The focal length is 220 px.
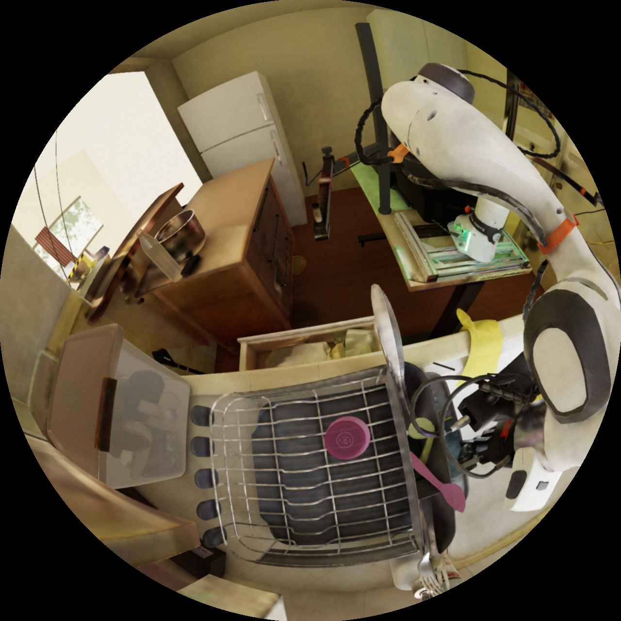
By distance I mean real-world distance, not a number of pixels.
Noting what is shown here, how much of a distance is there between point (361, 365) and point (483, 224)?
55.9cm

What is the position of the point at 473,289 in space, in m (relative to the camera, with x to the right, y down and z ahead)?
(0.633, -0.082, 0.667)

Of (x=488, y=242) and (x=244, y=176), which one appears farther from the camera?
(x=244, y=176)

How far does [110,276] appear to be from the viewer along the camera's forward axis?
2.268ft

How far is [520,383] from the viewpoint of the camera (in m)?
0.155

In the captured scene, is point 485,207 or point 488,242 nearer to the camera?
point 485,207

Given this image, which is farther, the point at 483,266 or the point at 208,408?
the point at 483,266

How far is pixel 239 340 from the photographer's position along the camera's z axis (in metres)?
0.650

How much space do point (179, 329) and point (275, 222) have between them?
987mm

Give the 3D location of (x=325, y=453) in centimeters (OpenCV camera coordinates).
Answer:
(2.6, 24.6, 31.3)

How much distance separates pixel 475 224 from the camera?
494mm

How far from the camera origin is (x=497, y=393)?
0.141 metres

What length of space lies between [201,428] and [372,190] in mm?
1209

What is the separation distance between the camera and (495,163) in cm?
11.8

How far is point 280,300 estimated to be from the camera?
128.5cm

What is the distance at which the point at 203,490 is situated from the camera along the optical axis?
1.111ft

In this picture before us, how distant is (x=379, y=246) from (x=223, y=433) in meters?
1.903

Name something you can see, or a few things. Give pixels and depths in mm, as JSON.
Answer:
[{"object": "dish rack", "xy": [201, 478], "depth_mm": 248}, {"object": "plastic bin", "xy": [98, 393], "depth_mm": 226}, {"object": "bottle", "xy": [169, 269], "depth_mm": 669}, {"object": "yellow glove", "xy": [485, 331], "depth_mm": 371}]
